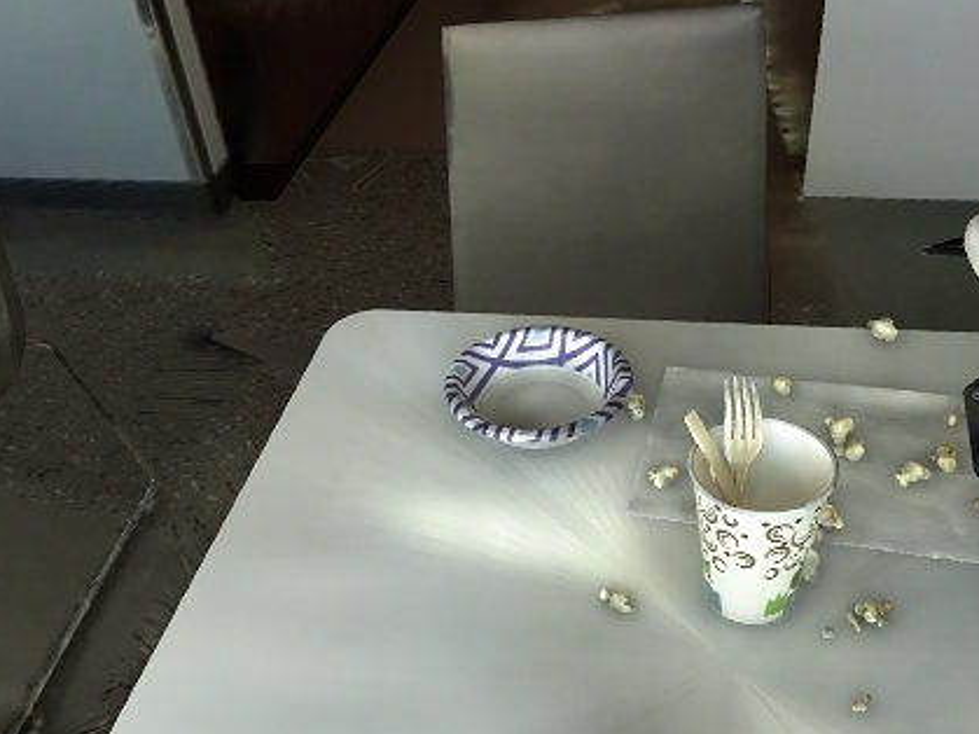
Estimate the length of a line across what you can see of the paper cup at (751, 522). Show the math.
True size ≈ 7.7 cm
Edges: (698, 530), (822, 512)
Apparent size = √((822 - 698)² + (530 - 512)²) = 125 px
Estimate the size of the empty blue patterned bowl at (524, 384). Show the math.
True size ≈ 14.9 cm
Edges: (443, 386), (633, 386)
Apparent size = 633 - 443 = 190 px
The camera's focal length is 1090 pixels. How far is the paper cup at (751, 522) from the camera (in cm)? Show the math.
Depth = focal length × true size / apparent size = 1090 × 7.7 / 125 = 67.1 cm
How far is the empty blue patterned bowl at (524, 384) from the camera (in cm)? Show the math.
Depth = focal length × true size / apparent size = 1090 × 14.9 / 190 = 85.5 cm
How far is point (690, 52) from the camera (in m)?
1.305
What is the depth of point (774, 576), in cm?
67.0
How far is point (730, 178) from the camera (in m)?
1.376
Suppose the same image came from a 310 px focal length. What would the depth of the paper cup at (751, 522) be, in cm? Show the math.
Depth = focal length × true size / apparent size = 310 × 7.7 / 125 = 19.1 cm
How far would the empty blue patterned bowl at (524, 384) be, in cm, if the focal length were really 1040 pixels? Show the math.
Depth = focal length × true size / apparent size = 1040 × 14.9 / 190 = 81.6 cm
